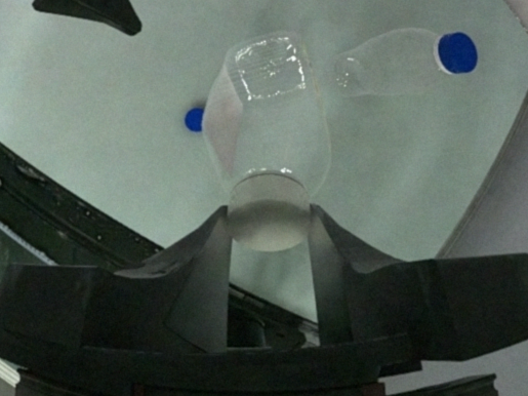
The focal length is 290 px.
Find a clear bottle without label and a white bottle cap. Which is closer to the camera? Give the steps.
Clear bottle without label: at (390, 71), depth ≈ 20.5 cm
White bottle cap: at (256, 203), depth ≈ 12.8 cm
Compare the depths: 12.8 < 20.5
Closer to the camera: white bottle cap
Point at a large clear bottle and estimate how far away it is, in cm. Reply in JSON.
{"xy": [271, 90], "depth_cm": 15.4}
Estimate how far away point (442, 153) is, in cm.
39.8
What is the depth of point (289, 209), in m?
0.131
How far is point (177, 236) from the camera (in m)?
0.378
